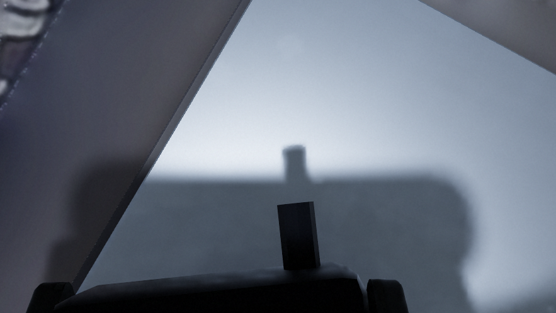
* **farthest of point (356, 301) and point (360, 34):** point (360, 34)
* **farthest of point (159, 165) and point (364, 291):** point (159, 165)
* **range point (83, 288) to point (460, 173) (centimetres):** 12.9
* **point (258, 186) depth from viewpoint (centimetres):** 19.5
